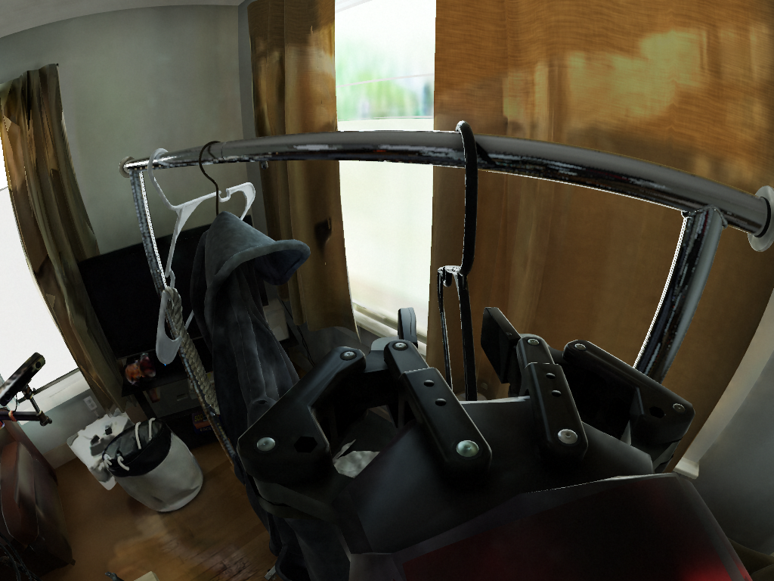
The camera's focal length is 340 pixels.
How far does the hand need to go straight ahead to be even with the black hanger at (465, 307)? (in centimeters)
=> 3.7 centimeters.
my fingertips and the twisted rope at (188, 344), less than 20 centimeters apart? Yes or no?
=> No.
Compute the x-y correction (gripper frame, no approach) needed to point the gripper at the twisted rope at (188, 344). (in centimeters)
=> Left: 33.4 centimeters, then down: 15.8 centimeters.
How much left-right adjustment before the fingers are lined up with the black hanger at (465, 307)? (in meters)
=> Right: 0.017 meters.
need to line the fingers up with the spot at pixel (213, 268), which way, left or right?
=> Left.
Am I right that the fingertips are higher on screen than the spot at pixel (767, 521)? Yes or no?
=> Yes.
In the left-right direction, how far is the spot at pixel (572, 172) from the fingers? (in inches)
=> Right: 2.6 inches.
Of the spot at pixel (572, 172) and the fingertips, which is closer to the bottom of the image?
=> The fingertips.
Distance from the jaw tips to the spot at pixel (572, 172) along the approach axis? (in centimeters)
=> 1.3 centimeters.
